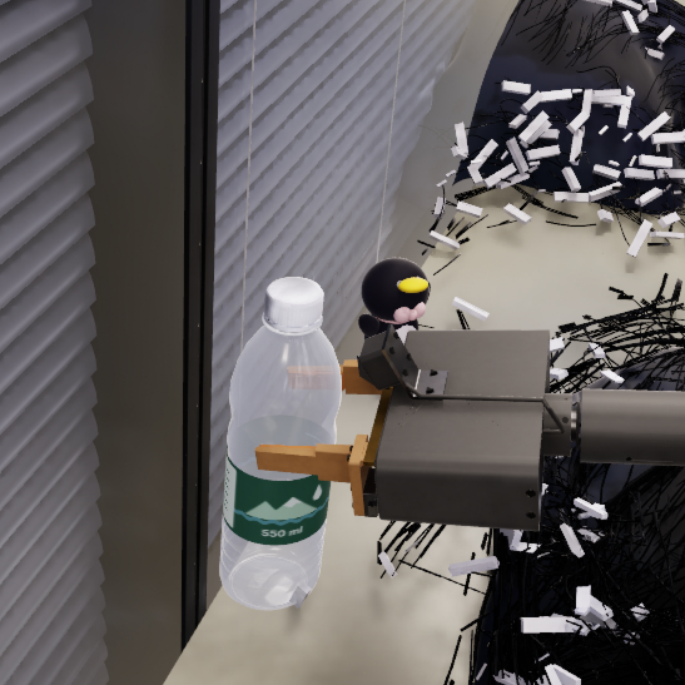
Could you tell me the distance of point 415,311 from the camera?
39.03 inches

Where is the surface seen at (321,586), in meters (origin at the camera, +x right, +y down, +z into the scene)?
(-0.014, 0.160, 0.817)

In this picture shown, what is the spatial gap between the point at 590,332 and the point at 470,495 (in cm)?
45.0

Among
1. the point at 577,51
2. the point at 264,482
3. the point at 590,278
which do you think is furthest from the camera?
the point at 577,51

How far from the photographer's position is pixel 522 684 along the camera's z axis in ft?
2.298

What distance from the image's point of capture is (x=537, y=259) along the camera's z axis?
1212mm

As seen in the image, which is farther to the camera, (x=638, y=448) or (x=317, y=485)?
(x=317, y=485)

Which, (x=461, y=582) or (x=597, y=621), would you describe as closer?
(x=597, y=621)

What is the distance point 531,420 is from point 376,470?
9.0 cm

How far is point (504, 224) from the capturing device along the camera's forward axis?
126.8 cm

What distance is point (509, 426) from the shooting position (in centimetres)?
67.3

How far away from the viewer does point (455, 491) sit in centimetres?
65.9

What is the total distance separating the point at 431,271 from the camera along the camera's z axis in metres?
1.177

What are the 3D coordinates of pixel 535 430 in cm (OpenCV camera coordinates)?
(10.4, 4.7, 66.8)

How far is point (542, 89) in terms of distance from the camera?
4.415 feet

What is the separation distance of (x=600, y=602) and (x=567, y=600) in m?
0.044

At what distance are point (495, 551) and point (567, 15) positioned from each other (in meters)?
0.849
